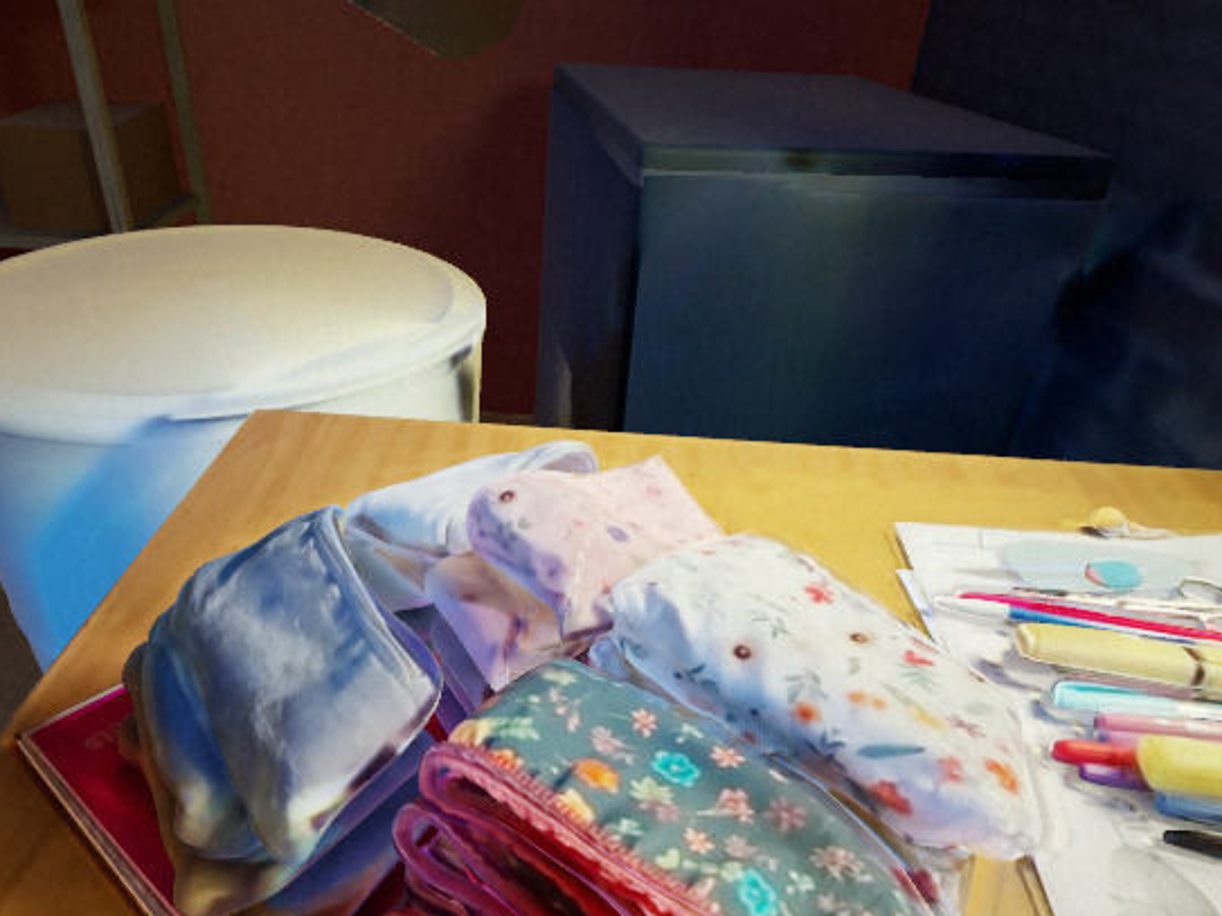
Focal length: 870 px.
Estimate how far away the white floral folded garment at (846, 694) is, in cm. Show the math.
Physical size ≈ 13.4 cm
Endpoints: (649, 562), (1041, 824)
Size in the image = √((1041 - 649)² + (824 - 562)²) = 471 px
Distance from the camera = focal length × physical size / size in the image = 870 × 13.4 / 471 = 24.8 cm
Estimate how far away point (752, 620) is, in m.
0.27
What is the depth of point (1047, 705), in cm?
39.0
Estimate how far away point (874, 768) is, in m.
0.24
